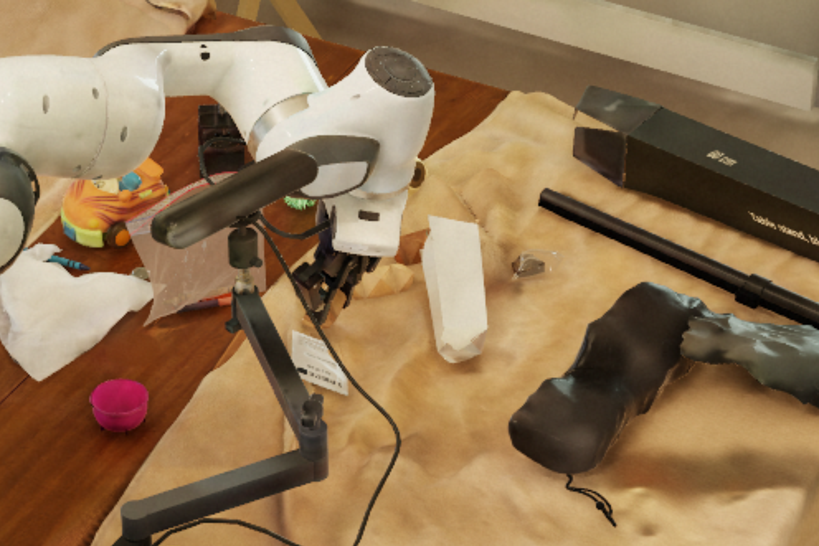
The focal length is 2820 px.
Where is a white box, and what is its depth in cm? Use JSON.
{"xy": [454, 241], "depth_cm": 298.7}
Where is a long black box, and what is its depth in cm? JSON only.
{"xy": [649, 145], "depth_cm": 312.5}
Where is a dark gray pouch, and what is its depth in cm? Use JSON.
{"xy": [786, 358], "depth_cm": 284.5}
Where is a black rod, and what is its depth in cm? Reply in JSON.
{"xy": [600, 221], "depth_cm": 310.5}
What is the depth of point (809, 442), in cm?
281.9
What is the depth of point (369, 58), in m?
2.669
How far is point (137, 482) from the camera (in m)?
2.796
